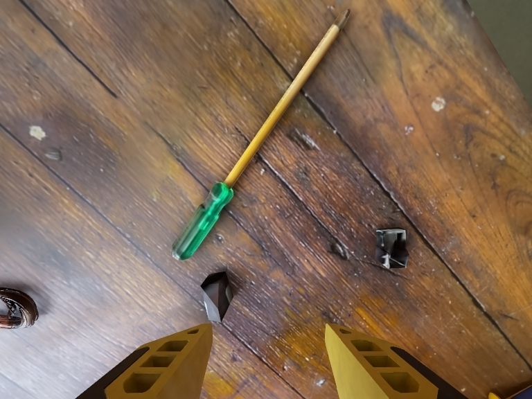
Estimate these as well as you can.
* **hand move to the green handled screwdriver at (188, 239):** left: 63 millimetres, up: 42 millimetres, forward: 43 millimetres
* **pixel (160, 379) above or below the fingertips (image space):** below
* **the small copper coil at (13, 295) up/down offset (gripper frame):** down: 11 millimetres
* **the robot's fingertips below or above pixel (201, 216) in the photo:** below
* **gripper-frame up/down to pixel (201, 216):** up: 61 millimetres
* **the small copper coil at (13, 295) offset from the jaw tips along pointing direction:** 48 millimetres
